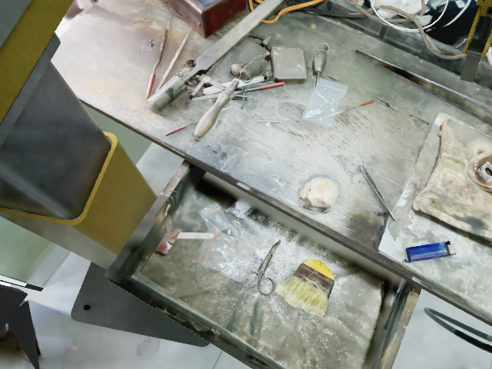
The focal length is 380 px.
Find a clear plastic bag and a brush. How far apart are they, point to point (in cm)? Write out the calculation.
Clear plastic bag: at (242, 255), depth ≈ 70.2 cm
Brush: at (314, 282), depth ≈ 67.9 cm
Difference in the image plane ≈ 14.1 cm
Depth difference = 70.2 - 67.9 = 2.3 cm
Straight-line distance = sqrt(difference in the image plane^2 + depth difference^2) = sqrt(14.1^2 + 2.3^2) = 14.3 cm
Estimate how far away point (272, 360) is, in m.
0.62
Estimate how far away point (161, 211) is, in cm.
65.4
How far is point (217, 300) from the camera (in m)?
0.67
